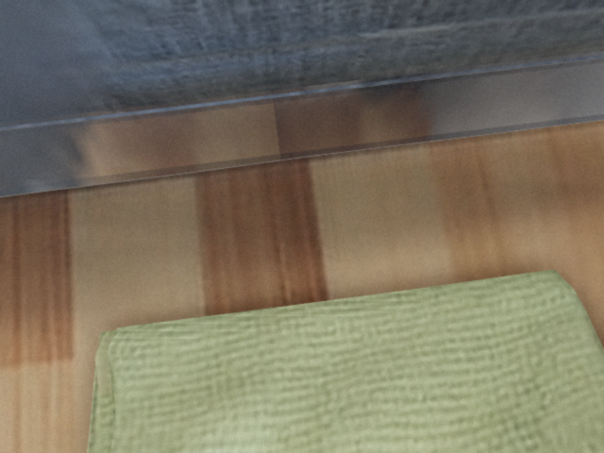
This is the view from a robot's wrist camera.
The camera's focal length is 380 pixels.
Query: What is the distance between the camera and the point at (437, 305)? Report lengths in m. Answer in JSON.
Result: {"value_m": 0.082}
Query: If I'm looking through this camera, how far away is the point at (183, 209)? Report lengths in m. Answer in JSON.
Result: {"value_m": 0.095}
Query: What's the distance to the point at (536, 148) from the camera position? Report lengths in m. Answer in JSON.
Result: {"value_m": 0.099}
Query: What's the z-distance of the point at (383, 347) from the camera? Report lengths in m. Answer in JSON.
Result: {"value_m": 0.079}
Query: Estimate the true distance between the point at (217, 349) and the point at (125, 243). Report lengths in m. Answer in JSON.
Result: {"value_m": 0.036}
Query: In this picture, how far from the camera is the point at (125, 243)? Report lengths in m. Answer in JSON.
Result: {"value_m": 0.093}
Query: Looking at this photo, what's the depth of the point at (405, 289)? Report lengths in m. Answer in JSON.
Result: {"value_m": 0.092}
